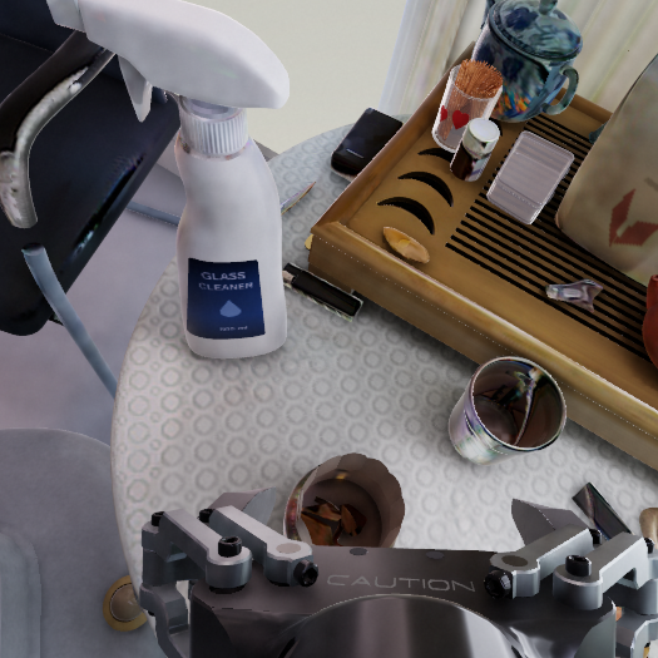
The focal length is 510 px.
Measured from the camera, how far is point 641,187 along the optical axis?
36.9 centimetres

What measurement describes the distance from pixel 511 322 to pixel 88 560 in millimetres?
610

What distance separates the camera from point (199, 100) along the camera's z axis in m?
0.222

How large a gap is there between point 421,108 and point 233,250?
29.4cm

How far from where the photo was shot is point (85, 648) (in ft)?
2.054

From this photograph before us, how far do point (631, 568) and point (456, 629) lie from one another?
0.236 feet

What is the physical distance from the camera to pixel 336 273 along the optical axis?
1.457 feet

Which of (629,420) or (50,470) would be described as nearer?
(629,420)

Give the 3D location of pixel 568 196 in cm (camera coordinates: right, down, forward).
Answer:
(20.2, -11.2, 42.0)

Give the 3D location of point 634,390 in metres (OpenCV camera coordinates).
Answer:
(0.235, 0.047, 0.376)

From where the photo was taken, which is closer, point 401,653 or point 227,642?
point 401,653

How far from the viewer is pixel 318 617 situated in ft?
0.286

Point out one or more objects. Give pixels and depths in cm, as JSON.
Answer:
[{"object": "cup", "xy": [509, 390], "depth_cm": 39.9}, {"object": "white spray bottle", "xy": [223, 198], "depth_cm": 26.2}]

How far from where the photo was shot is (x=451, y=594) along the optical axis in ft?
0.358

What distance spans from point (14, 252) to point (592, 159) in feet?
2.229

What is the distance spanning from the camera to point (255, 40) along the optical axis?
0.680ft

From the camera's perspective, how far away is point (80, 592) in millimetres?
653

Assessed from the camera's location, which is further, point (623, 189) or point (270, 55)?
point (623, 189)
